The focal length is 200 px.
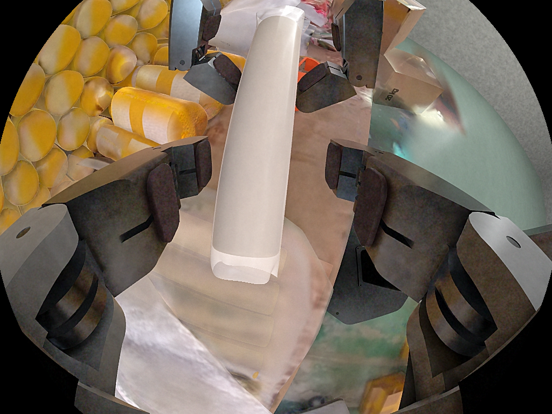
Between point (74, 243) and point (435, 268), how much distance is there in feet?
0.305

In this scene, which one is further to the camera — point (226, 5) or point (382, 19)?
point (226, 5)

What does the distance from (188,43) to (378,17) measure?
0.456 feet

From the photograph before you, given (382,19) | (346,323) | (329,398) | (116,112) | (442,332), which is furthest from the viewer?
(329,398)

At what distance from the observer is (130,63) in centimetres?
26.4

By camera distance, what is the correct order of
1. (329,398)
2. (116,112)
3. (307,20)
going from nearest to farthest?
(116,112)
(307,20)
(329,398)

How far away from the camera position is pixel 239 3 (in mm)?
358

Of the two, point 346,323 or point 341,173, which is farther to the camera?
point 346,323

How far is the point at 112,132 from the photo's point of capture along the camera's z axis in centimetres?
28.5

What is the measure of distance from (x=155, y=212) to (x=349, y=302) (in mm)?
852

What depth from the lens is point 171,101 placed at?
256mm

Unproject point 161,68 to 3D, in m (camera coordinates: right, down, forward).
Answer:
(-0.244, -0.298, 0.293)

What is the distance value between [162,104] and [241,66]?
0.654 ft

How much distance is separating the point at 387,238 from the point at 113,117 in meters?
0.497

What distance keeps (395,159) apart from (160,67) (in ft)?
1.546

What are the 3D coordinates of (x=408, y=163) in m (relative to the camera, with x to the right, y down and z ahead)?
(0.062, -0.020, 0.075)

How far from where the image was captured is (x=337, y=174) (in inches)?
4.59

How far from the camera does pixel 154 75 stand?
11.56 inches

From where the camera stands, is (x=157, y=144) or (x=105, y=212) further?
(x=157, y=144)

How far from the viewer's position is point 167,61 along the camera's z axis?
31.7 centimetres

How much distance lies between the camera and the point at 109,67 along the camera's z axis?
22.3 centimetres

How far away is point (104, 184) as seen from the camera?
0.039m

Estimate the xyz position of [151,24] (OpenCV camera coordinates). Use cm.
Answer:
(-28.2, -41.3, 23.4)
